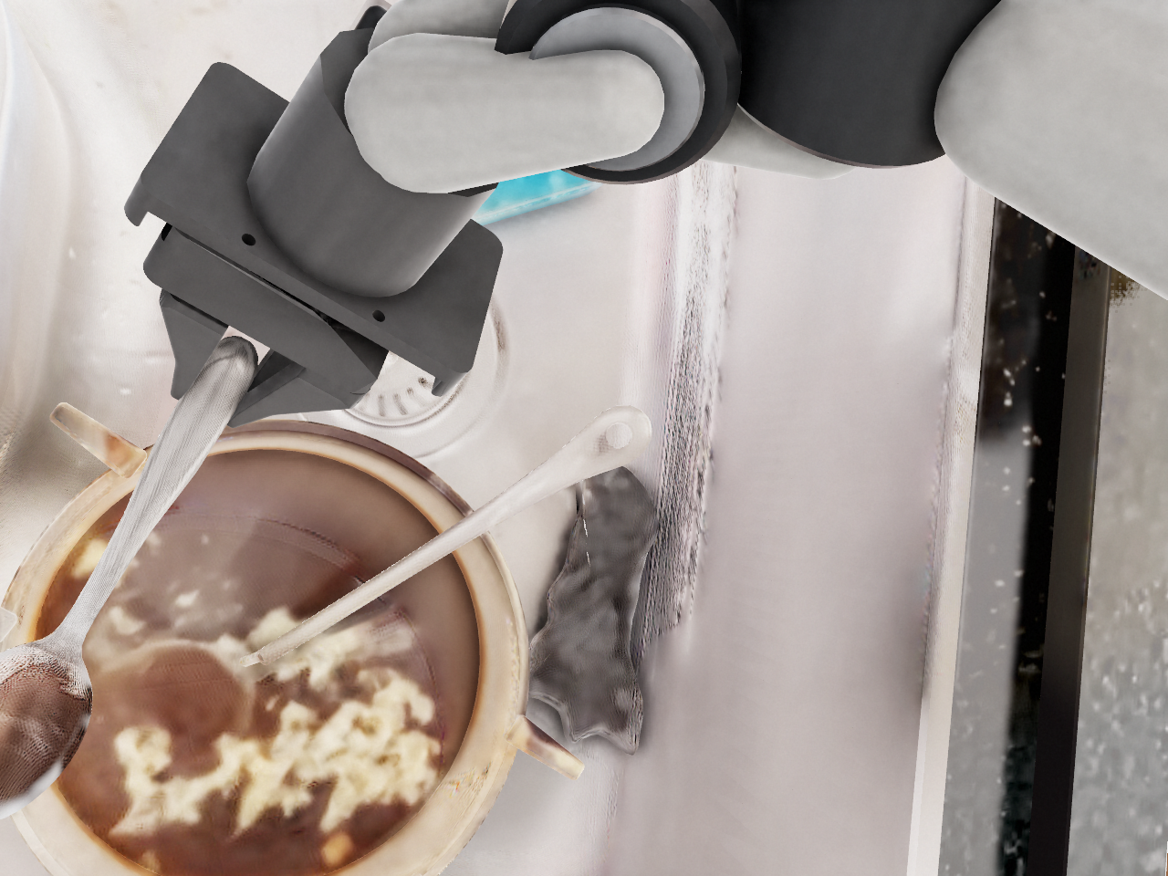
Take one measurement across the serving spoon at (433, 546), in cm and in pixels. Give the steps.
Real size ≈ 21.3 cm
Edge pixels: (239, 663), (648, 418)
Size in the image = √((648 − 239)² + (663 − 418)²) = 477 px
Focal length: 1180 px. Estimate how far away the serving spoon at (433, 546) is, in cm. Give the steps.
Distance from the camera = focal length × real size ÷ size in the image = 1180 × 21.3 ÷ 477 = 52.7 cm
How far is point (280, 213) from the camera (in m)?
0.314
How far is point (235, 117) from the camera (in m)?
0.336
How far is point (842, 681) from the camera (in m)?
0.487
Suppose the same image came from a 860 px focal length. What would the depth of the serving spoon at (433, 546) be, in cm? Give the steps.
Distance from the camera = focal length × real size ÷ size in the image = 860 × 21.3 ÷ 477 = 38.4 cm
